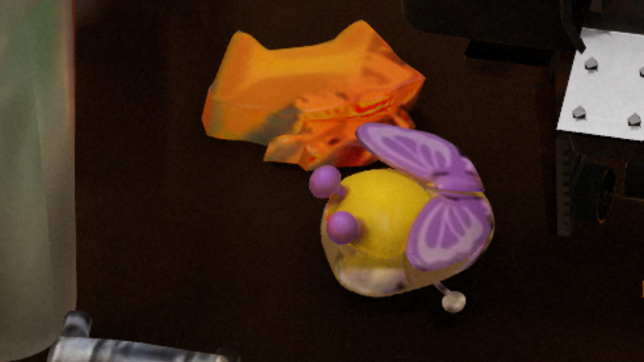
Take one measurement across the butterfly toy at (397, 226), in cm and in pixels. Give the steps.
Actual size ~ 5.7 cm
Edges: (383, 296), (417, 129)
Size in the image = sqrt((417 - 383)**2 + (296 - 129)**2) = 170 px
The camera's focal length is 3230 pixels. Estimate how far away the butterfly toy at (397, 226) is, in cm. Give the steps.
Depth = focal length * actual size / size in the image = 3230 * 5.7 / 170 = 108.3 cm
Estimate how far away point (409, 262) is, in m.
1.027
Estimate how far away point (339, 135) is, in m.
1.091
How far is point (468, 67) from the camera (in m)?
0.962
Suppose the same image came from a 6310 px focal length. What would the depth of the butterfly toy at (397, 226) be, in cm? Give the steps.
Depth = focal length * actual size / size in the image = 6310 * 5.7 / 170 = 211.6 cm
